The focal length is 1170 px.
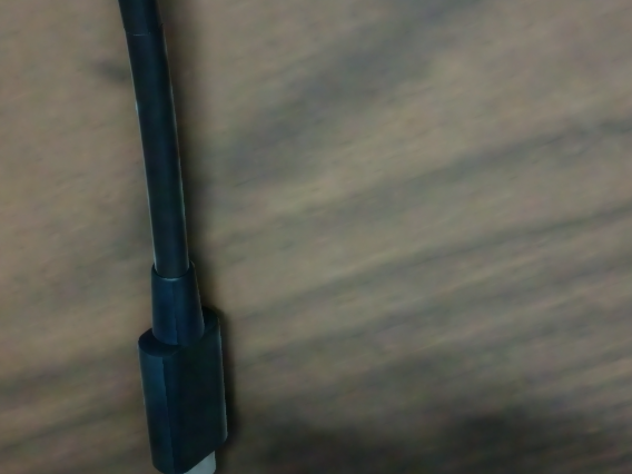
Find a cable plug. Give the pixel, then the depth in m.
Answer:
(176, 423), 0.155 m

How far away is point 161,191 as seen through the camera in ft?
0.445

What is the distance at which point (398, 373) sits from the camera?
0.165m

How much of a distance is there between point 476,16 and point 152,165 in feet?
0.133

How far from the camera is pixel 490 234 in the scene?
15.1 cm

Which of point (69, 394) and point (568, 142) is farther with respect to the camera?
point (69, 394)

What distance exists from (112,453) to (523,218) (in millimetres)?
70

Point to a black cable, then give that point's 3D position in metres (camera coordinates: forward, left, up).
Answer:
(168, 245), at (0.141, 0.018, -0.001)

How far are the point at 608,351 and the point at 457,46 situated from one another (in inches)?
2.08

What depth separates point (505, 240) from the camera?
152mm

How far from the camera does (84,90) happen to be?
13.8 centimetres

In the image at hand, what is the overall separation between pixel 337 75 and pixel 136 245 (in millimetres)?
35

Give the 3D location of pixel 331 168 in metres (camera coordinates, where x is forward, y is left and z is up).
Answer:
(0.145, -0.002, 0.008)

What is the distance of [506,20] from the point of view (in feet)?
0.441

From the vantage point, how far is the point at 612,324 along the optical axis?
0.527 feet

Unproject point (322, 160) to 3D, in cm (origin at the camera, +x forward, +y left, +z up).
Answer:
(14.5, -0.1, 0.9)

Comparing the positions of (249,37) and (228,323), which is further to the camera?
(228,323)

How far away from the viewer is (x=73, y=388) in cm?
16.5
